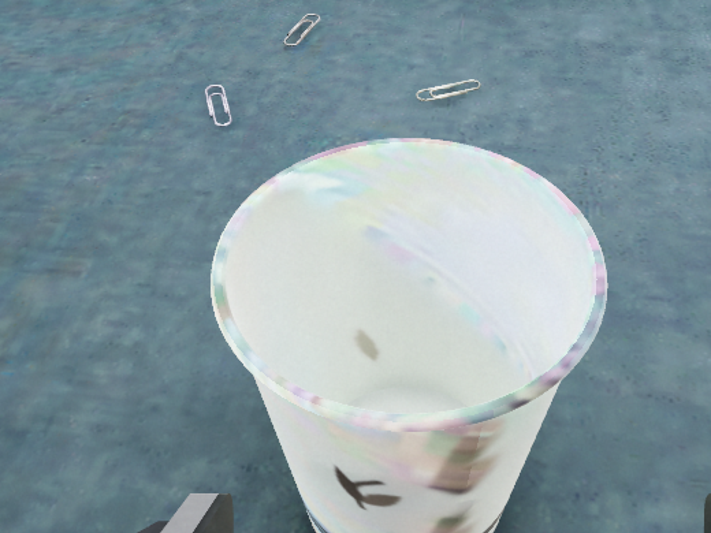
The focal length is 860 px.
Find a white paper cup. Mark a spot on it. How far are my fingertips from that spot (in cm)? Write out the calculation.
Where the fingertips would meet: at (467, 532), depth: about 16.2 cm
White paper cup: at (468, 321), depth: about 22.5 cm
Ahead = object depth - fingertip depth = 22.5 - 16.2 = 6.3 cm
Right of the fingertips: about 0.3 cm
Down from the fingertips: about -3.2 cm
Straight-line distance = sqrt(ahead^2 + right^2 + down^2) = sqrt(6.3^2 + 0.3^2 + (-3.2)^2) = 7.1 cm
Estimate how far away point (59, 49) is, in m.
0.382
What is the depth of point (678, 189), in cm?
32.3
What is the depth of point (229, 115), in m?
0.345
